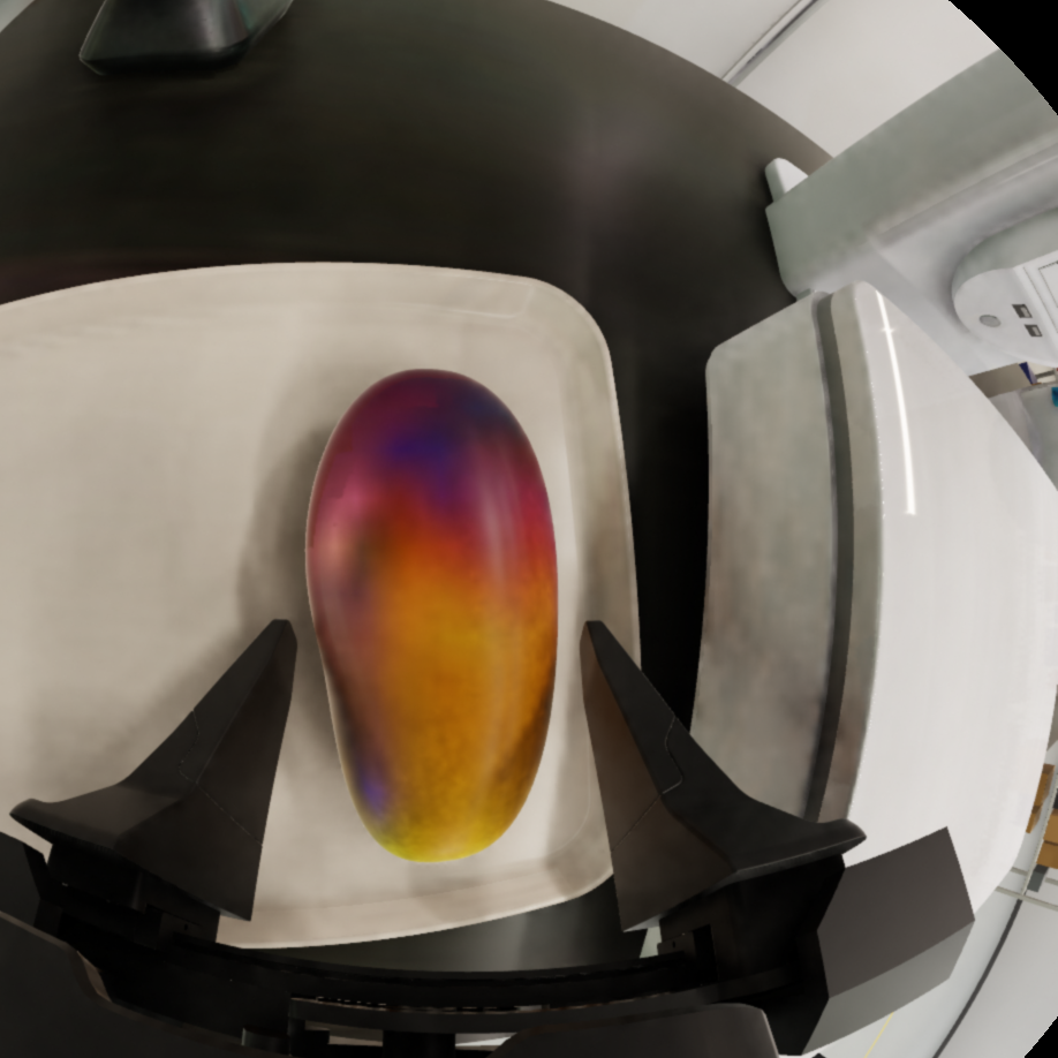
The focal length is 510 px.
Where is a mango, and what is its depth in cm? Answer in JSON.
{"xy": [445, 520], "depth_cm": 10.6}
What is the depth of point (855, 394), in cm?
11.1
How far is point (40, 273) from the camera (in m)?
0.128
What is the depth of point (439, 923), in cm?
15.0
